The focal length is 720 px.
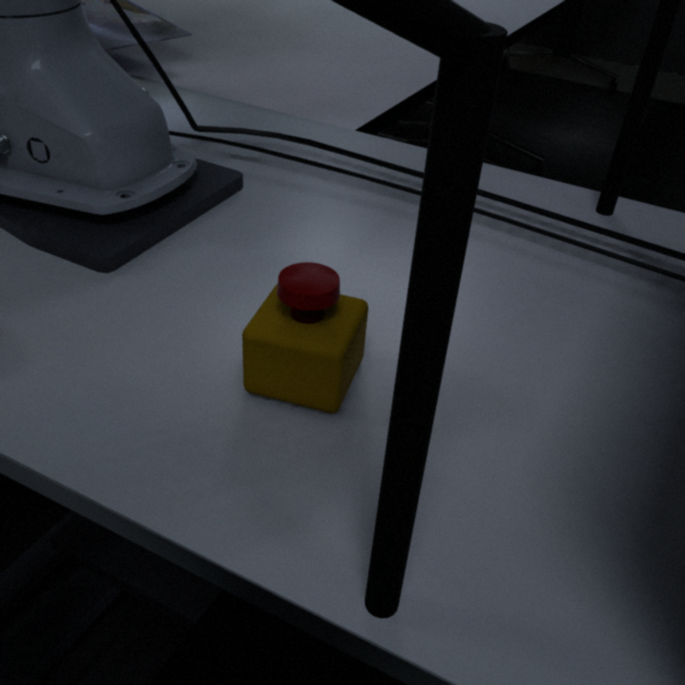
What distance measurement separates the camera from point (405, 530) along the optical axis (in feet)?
1.078

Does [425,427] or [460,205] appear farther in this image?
[425,427]

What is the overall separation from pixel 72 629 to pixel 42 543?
0.157 m

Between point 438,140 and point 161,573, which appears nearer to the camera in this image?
point 438,140

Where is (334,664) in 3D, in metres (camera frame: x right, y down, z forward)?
(-0.010, 0.398, 0.890)

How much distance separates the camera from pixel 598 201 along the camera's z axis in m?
0.757

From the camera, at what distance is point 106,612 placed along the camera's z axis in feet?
3.865

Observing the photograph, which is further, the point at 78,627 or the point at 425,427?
the point at 78,627

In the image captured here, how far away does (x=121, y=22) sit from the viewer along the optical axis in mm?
1093

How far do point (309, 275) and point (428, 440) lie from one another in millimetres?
197

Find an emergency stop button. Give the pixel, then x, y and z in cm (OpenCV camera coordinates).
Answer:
(318,329), at (-1.6, -0.8, 47.2)

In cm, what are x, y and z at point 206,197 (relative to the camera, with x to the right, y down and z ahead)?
(-13.2, -14.1, 70.1)

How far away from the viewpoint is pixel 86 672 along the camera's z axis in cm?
109.8

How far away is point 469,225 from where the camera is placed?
23.8 centimetres

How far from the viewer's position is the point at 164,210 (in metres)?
0.674

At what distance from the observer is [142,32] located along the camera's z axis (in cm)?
107.6

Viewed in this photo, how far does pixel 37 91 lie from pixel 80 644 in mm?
875

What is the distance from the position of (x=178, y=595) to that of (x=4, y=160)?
670 millimetres
